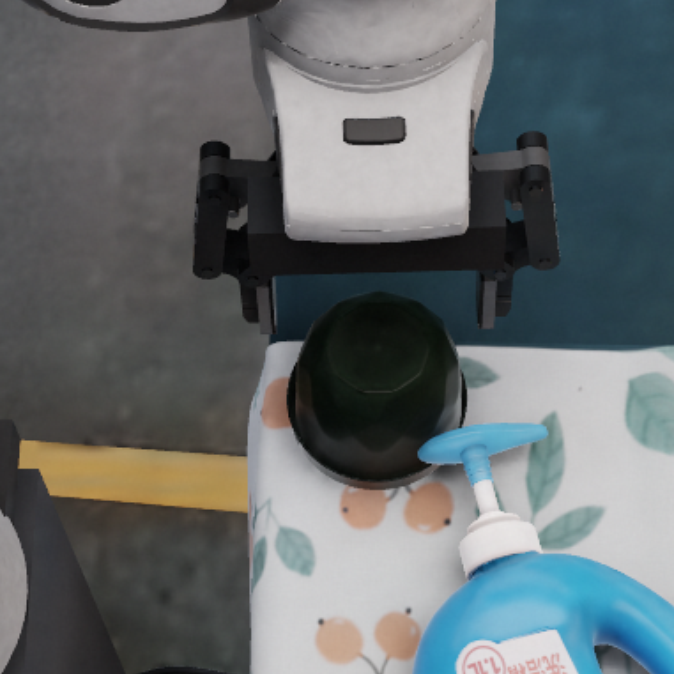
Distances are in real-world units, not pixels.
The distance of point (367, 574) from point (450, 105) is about 31.5 cm.
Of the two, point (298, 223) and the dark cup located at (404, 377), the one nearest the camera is point (298, 223).
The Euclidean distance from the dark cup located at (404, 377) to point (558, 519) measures 10.8 cm.
